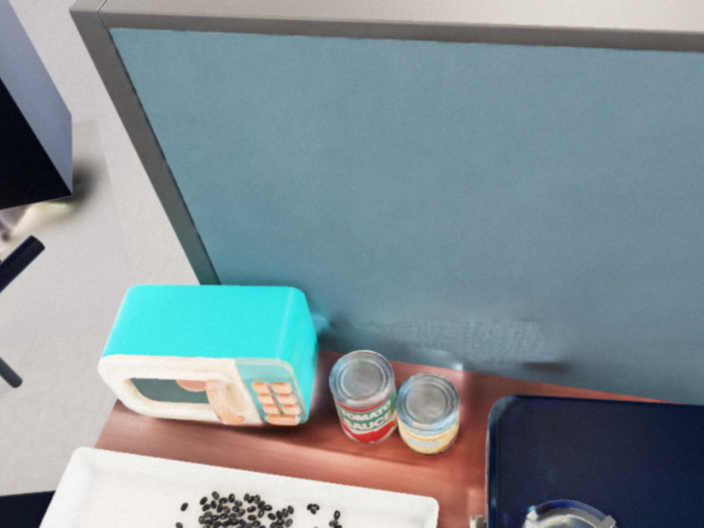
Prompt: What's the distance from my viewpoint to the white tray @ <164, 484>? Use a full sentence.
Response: Looking through the camera, the white tray @ <164, 484> is about 72.3 centimetres away.

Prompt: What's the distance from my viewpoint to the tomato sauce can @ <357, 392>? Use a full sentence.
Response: Looking through the camera, the tomato sauce can @ <357, 392> is about 67.6 centimetres away.

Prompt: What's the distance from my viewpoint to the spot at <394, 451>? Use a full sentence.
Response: Looking through the camera, the spot at <394, 451> is about 71.9 centimetres away.

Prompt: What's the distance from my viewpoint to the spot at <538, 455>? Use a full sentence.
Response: Looking through the camera, the spot at <538, 455> is about 63.2 centimetres away.

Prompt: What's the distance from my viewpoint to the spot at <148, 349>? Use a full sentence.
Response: Looking through the camera, the spot at <148, 349> is about 67.9 centimetres away.

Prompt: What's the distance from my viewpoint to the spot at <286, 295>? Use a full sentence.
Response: Looking through the camera, the spot at <286, 295> is about 70.1 centimetres away.

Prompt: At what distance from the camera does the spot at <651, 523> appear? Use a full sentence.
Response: As far as I can tell, the spot at <651, 523> is 58.3 centimetres from the camera.

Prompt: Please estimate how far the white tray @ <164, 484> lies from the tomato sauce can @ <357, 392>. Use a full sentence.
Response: Measured point to point, the white tray @ <164, 484> and the tomato sauce can @ <357, 392> are 23.2 centimetres apart.

